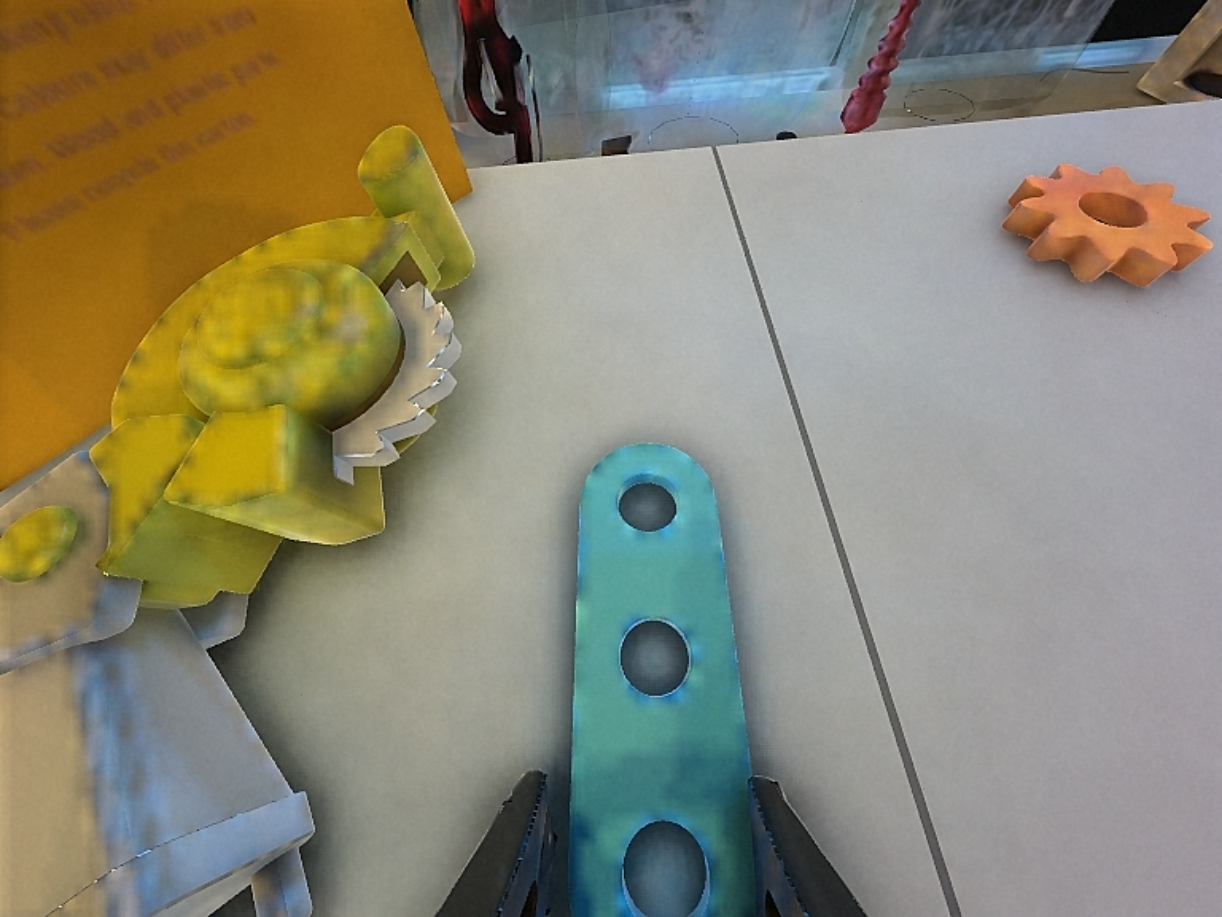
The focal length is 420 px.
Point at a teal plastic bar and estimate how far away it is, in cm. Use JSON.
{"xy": [684, 779], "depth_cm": 7.9}
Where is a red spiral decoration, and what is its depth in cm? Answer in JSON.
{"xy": [871, 85], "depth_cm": 74.1}
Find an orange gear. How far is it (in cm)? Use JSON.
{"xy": [1065, 214], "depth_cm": 14.3}
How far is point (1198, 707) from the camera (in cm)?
8.6
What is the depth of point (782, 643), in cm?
9.5
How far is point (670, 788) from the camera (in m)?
0.078
